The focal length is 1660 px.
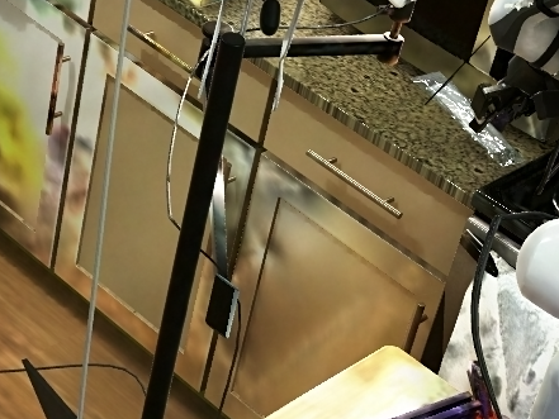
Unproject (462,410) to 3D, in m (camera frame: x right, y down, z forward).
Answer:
(0.237, 0.262, 2.152)

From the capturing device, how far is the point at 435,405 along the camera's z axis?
84.63 inches

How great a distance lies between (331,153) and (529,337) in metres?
0.53

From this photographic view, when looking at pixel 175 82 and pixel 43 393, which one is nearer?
pixel 43 393

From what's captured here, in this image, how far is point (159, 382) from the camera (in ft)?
6.20

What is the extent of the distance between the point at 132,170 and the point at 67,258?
1.025 ft

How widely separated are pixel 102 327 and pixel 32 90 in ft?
1.71

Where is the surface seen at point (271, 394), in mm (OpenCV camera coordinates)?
(-14, 335, 2993)

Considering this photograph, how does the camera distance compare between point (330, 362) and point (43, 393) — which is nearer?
point (43, 393)

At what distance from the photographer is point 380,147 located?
2.58 metres

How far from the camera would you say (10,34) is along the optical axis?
125.45 inches

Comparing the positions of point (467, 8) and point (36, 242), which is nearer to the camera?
point (467, 8)

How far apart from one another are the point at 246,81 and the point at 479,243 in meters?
0.58

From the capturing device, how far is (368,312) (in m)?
2.75

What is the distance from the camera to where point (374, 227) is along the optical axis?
268.8 cm

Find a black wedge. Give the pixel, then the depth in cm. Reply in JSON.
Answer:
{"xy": [56, 412], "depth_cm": 165.9}

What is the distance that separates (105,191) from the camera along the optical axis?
58.87 inches

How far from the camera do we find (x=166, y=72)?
2.90 metres
